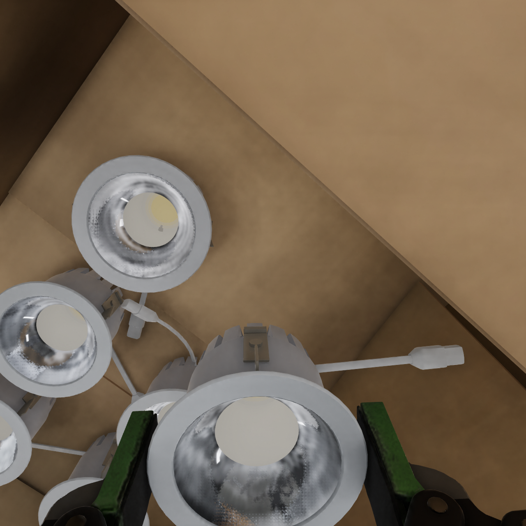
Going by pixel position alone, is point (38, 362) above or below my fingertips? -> Above.
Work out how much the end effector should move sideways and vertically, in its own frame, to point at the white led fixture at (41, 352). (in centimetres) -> Left 11.8 cm / down 1.9 cm.
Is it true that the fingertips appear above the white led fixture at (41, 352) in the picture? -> No.
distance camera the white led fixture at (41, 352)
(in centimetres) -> 23.7 cm.
